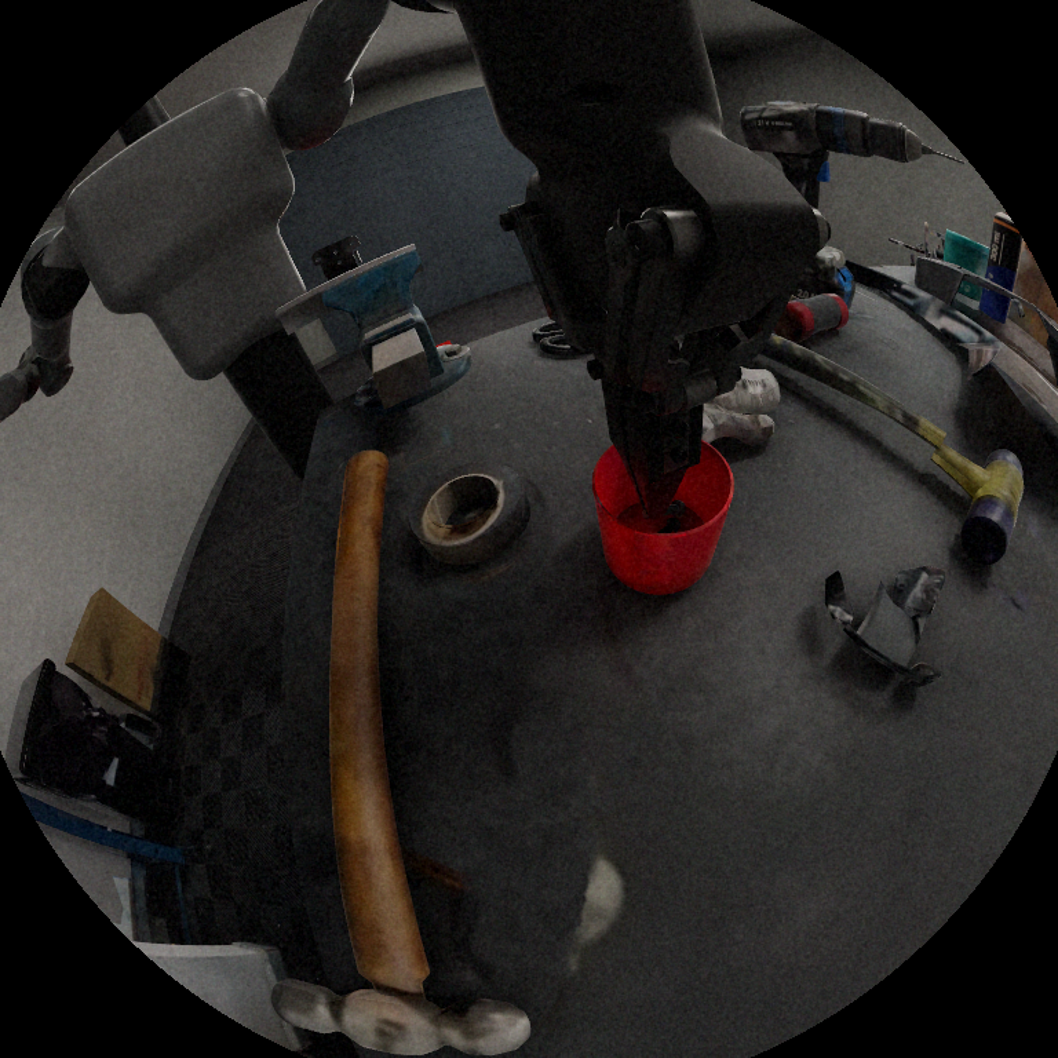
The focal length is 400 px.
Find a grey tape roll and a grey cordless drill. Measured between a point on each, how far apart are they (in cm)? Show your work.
Grey tape roll: at (422, 515), depth ≈ 19.6 cm
Grey cordless drill: at (803, 178), depth ≈ 21.2 cm
Offset in the image plane ≈ 47.7 cm
Depth offset = 21.2 - 19.6 = 1.6 cm
Distance = √(offset in the image plane² + depth offset²) = √(47.7² + 1.6²) = 47.7 cm
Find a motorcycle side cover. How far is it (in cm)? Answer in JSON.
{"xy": [886, 285], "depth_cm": 30.7}
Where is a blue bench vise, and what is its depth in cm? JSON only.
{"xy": [387, 299], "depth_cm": 29.8}
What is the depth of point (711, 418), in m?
0.187
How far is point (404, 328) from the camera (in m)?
0.283
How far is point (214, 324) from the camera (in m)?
0.350
